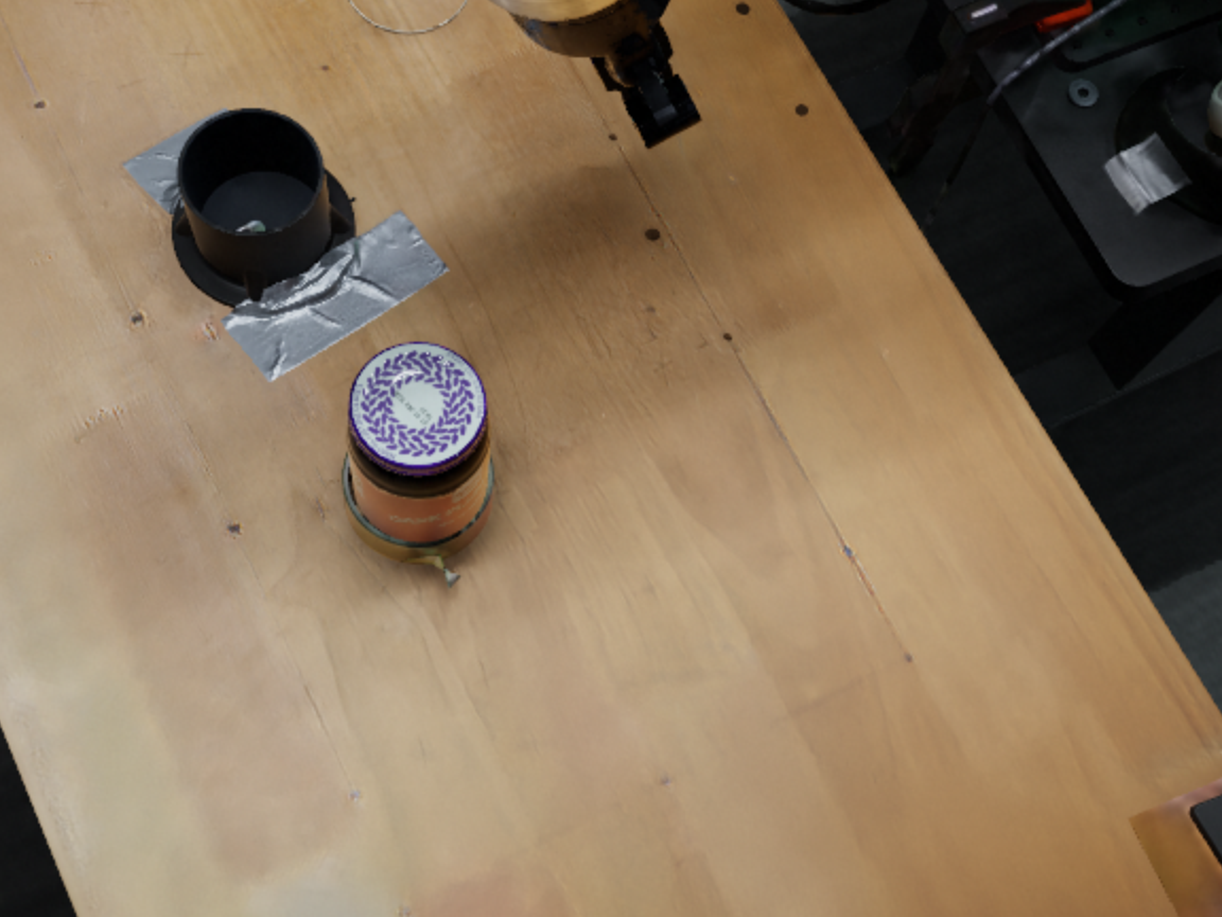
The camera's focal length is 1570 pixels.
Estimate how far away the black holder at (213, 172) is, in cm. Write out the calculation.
Actual span ~ 9.6 cm
Edges: (195, 129), (298, 275)
Span in pixels = sqrt((298 - 195)**2 + (275 - 129)**2) = 179 px
Distance from the camera = focal length * actual span / span in pixels = 1570 * 9.6 / 179 = 84.2 cm
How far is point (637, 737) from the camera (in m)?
0.83
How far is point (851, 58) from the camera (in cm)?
202.0
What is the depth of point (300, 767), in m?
0.81
